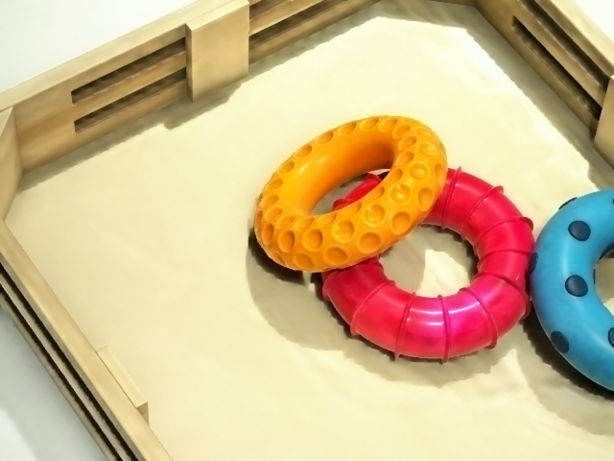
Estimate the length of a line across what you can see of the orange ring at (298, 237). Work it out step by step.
Physical span ≈ 8.8 cm
Edges: (263, 248), (439, 137)
Span in the image = √((439 − 263)² + (248 − 137)²) = 208 px
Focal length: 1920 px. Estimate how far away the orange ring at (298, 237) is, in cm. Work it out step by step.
Distance = focal length × physical span / span in the image = 1920 × 8.8 / 208 = 81.2 cm
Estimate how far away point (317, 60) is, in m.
0.907
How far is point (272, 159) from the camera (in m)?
0.872
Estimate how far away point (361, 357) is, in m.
0.814
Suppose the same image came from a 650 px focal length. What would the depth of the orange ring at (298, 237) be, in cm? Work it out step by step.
Distance = focal length × physical span / span in the image = 650 × 8.8 / 208 = 27.5 cm
